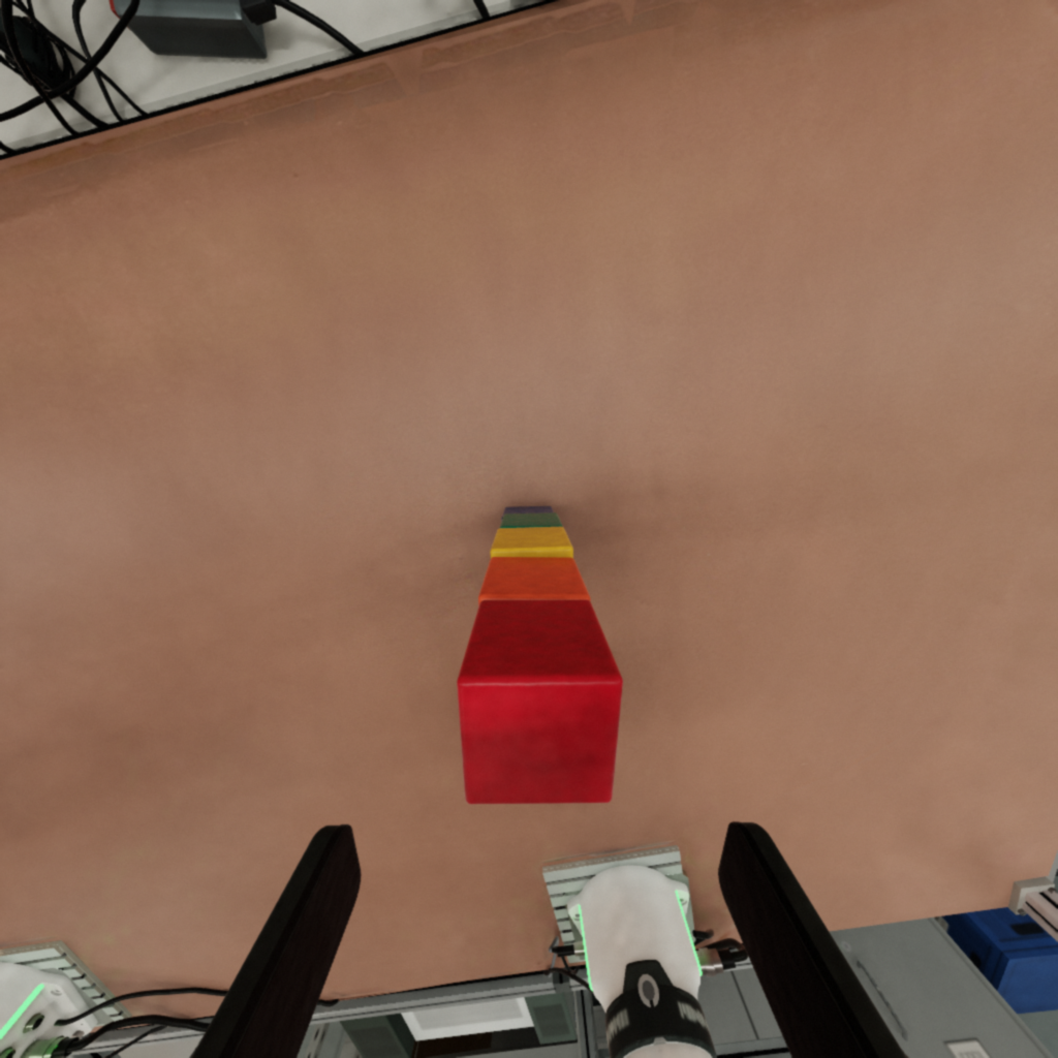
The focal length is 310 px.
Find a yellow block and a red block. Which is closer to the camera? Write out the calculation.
Yellow block: pixel (516, 546), depth ≈ 19.2 cm
Red block: pixel (538, 682), depth ≈ 8.9 cm
Depths: 8.9 < 19.2
Closer: red block
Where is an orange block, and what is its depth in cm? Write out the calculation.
Location: (555, 576)
Endpoints: (483, 581), (581, 577)
Apparent size = sqrt((581 - 483)^2 + (581 - 577)^2) = 98 px
Real size ≈ 4.9 cm
Depth = focal length * real size / apparent size = 310 * 4.9 / 98 = 15.5 cm
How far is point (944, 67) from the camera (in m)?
0.248
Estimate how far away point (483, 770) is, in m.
0.097
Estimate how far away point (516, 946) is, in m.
0.532
